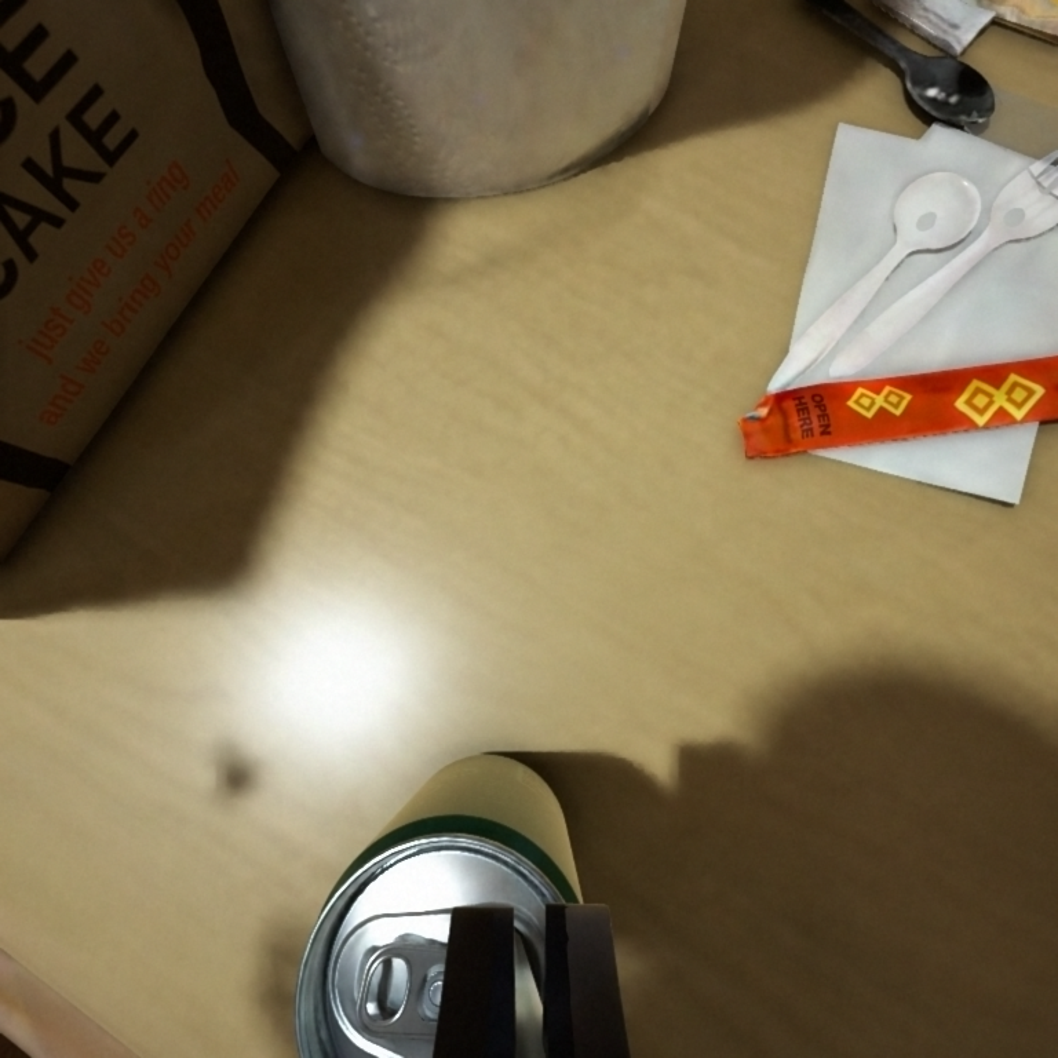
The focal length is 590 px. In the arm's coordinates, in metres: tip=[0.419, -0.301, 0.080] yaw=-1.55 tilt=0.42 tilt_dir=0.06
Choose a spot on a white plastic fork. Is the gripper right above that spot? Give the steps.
White plastic fork: pixel (1028, 190)
Going straight down, the gripper lands at: (535, 846)
Offset right in the picture ≈ 0.220 m
Offset up in the picture ≈ 0.243 m
Picture right, in the arm's axes = (cos(yaw), sin(yaw)) = (cos(-1.55), sin(-1.55)) = (0.021, -1.000)
Picture up, in the arm's axes = (-sin(yaw), cos(yaw)) = (1.000, 0.021)
Move = offset right × picture right + offset up × picture up = 0.220 × (0.021, -1.000) + 0.243 × (1.000, 0.021) = (0.248, -0.215) m
Goal = tip + move = (0.419, -0.301) + (0.248, -0.215) = (0.667, -0.516) m
Distance to move = √(0.248² + (-0.215)²) = 0.328 m
Lined up (within 0.02 m)? 0.328 ≥ 0.02, so no
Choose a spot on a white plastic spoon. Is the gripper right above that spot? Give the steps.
White plastic spoon: pixel (963, 204)
Going straight down, the gripper lands at: (535, 846)
Offset right in the picture ≈ 0.189 m
Offset up in the picture ≈ 0.236 m
Picture right, in the arm's axes = (cos(yaw), sin(yaw)) = (cos(-1.55), sin(-1.55)) = (0.021, -1.000)
Picture up, in the arm's axes = (-sin(yaw), cos(yaw)) = (1.000, 0.021)
Move = offset right × picture right + offset up × picture up = 0.189 × (0.021, -1.000) + 0.236 × (1.000, 0.021) = (0.240, -0.184) m
Goal = tip + move = (0.419, -0.301) + (0.240, -0.184) = (0.659, -0.485) m
Distance to move = √(0.240² + (-0.184)²) = 0.302 m
Lined up (within 0.02 m)? 0.302 ≥ 0.02, so no
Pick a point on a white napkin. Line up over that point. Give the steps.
White napkin: pixel (858, 234)
Going straight down, the gripper lands at: (535, 846)
Offset right in the picture ≈ 0.143 m
Offset up in the picture ≈ 0.223 m
Picture right, in the arm's axes = (cos(yaw), sin(yaw)) = (cos(-1.55), sin(-1.55)) = (0.021, -1.000)
Picture up, in the arm's axes = (-sin(yaw), cos(yaw)) = (1.000, 0.021)
Move = offset right × picture right + offset up × picture up = 0.143 × (0.021, -1.000) + 0.223 × (1.000, 0.021) = (0.226, -0.138) m
Goal = tip + move = (0.419, -0.301) + (0.226, -0.138) = (0.645, -0.439) m
Distance to move = √(0.226² + (-0.138)²) = 0.265 m
Lined up before the move (within 0.02 m)? 0.265 ≥ 0.02, so no
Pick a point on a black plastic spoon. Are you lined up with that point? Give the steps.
Black plastic spoon: pixel (960, 83)
Going straight down, the gripper lands at: (535, 846)
Offset right in the picture ≈ 0.199 m
Offset up in the picture ≈ 0.303 m
Picture right, in the arm's axes = (cos(yaw), sin(yaw)) = (cos(-1.55), sin(-1.55)) = (0.021, -1.000)
Picture up, in the arm's axes = (-sin(yaw), cos(yaw)) = (1.000, 0.021)
Move = offset right × picture right + offset up × picture up = 0.199 × (0.021, -1.000) + 0.303 × (1.000, 0.021) = (0.307, -0.193) m
Goal = tip + move = (0.419, -0.301) + (0.307, -0.193) = (0.726, -0.494) m
Distance to move = √(0.307² + (-0.193)²) = 0.363 m
Lined up (within 0.02 m)? 0.363 ≥ 0.02, so no
